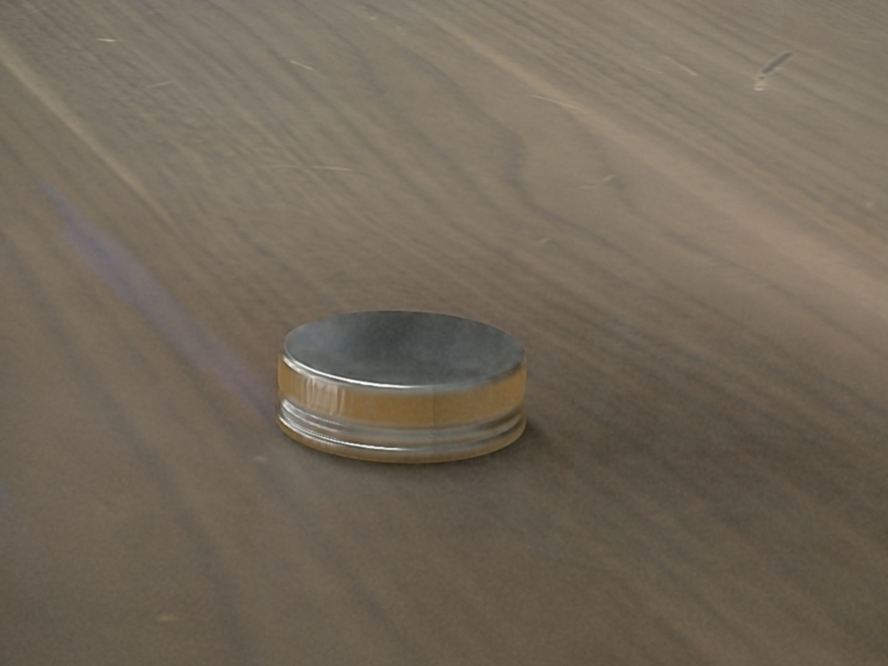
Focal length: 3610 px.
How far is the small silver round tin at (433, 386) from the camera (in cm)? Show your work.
Actual size ≈ 3.8 cm
Edge pixels: (279, 385), (525, 388)
Apparent size = √((525 − 279)² + (388 − 385)²) = 246 px
Depth = focal length × actual size ÷ apparent size = 3610 × 3.8 ÷ 246 = 55.8 cm
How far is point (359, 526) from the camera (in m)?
0.530
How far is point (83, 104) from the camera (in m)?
0.752
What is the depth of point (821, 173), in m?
0.729
